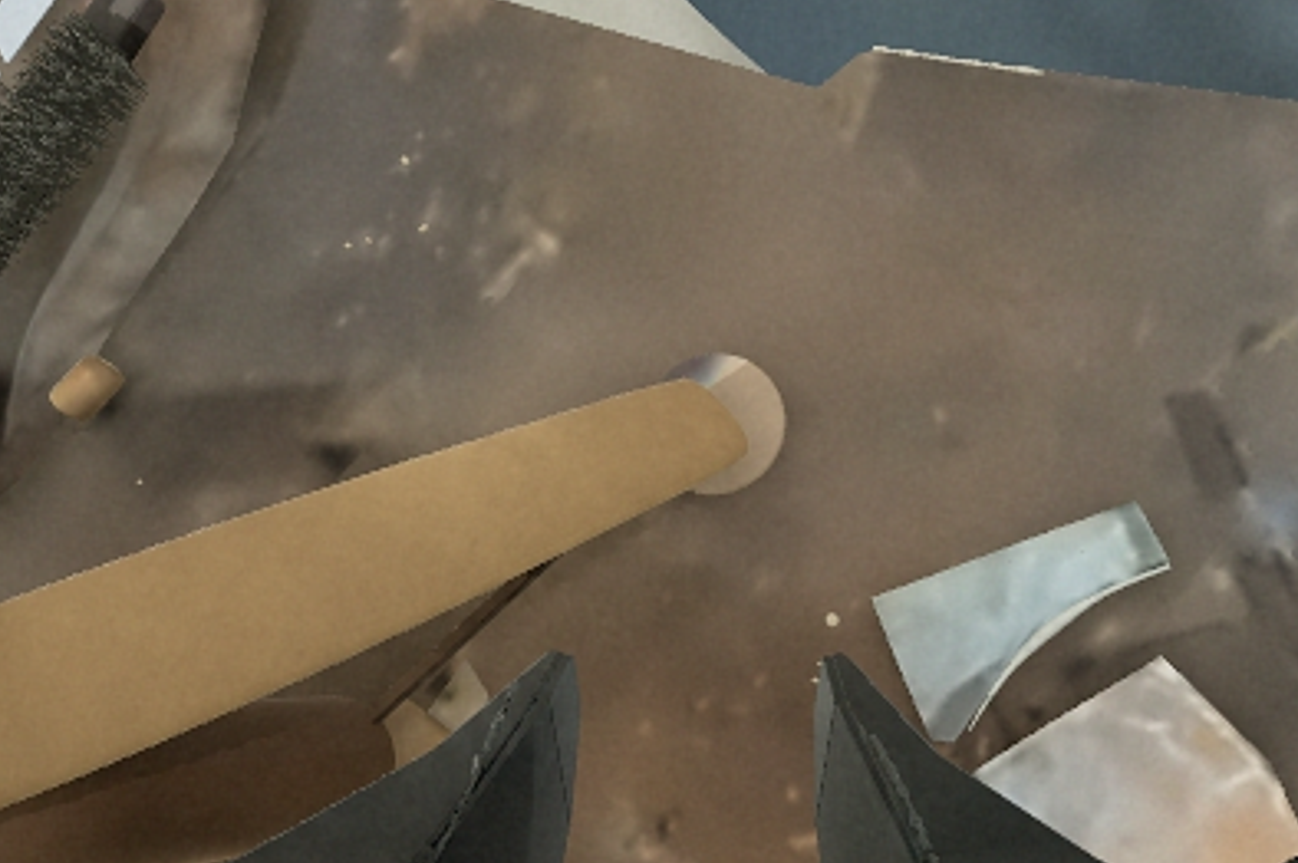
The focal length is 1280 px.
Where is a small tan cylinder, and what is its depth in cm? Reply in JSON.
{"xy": [80, 380], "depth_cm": 38.5}
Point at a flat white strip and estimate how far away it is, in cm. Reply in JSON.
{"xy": [8, 37], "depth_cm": 40.2}
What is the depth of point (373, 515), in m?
0.264
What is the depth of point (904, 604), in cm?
36.0
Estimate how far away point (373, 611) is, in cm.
24.9
